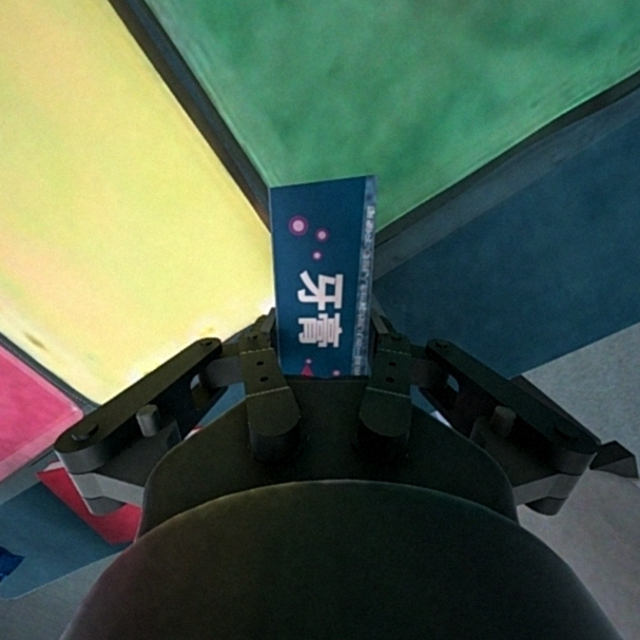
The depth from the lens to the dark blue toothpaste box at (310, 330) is 13 centimeters.
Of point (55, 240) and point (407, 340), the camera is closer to point (407, 340).
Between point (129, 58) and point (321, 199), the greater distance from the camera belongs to point (129, 58).
